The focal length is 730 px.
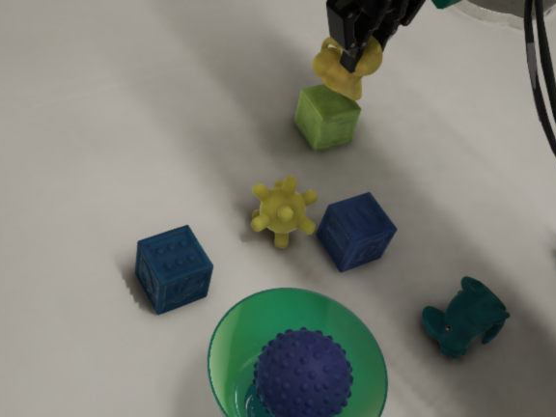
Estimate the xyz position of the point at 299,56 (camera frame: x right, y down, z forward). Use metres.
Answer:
(0.029, -0.204, 0.982)

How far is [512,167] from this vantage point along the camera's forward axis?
3.059 feet

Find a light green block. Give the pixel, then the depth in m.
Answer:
(332, 119), 0.845 m

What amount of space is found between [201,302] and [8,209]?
0.22 metres

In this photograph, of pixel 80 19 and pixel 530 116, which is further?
pixel 530 116

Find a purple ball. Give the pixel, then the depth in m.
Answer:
(301, 358), 0.605 m

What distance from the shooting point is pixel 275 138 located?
0.88 m

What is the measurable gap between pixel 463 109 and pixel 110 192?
48.6 centimetres

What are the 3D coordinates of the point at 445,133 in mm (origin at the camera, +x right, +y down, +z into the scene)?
(214, -96, 946)

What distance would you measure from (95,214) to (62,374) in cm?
18.0

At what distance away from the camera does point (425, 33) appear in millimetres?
1072

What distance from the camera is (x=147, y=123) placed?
33.52 inches

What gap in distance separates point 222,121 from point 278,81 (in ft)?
0.36

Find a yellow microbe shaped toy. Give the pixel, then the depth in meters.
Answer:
[280,209], 0.732 meters

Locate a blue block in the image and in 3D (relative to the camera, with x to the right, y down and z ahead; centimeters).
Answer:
[161, 257], at (-10.8, 4.5, 67.7)

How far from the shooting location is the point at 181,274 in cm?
66.8

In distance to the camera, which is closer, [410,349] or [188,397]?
[188,397]

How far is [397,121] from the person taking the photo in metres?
0.94

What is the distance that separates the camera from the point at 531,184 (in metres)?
0.92

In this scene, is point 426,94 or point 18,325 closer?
point 18,325

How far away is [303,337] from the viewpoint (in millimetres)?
624

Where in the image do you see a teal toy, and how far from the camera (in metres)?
[476, 307], 0.725 metres
